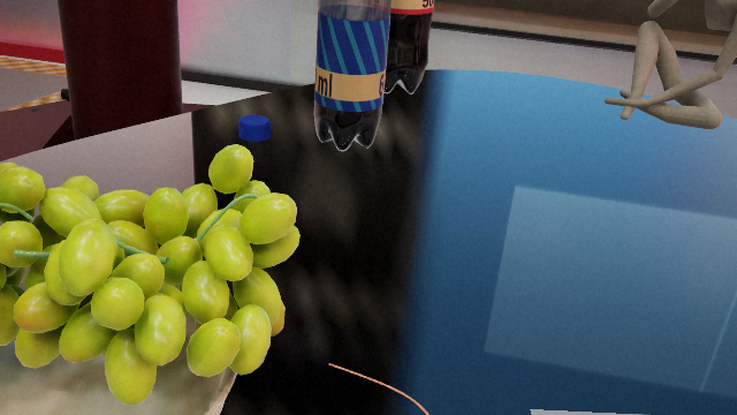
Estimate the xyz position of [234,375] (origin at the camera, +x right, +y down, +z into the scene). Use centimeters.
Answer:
(-6.1, 7.6, 32.7)

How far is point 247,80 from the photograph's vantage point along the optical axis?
78.43 inches

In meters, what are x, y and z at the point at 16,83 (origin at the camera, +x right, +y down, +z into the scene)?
(-0.936, -0.329, 1.905)

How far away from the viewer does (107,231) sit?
28.2cm

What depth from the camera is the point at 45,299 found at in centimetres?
29.1

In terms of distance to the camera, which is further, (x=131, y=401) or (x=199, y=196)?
(x=199, y=196)

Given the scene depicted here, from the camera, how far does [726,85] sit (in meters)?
1.745

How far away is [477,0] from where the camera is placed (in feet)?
6.724

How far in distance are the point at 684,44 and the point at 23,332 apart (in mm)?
1829

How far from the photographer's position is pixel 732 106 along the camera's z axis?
176.2 centimetres

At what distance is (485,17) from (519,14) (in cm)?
13.5

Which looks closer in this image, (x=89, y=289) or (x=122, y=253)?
(x=89, y=289)

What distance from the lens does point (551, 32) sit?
1.809 meters

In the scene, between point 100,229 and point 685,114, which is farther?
point 685,114

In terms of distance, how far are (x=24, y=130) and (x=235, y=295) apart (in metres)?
0.817

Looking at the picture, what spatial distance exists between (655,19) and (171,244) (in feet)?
6.385

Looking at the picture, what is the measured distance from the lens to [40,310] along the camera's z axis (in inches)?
11.37

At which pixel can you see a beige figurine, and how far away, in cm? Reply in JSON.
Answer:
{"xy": [660, 55], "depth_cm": 85.2}
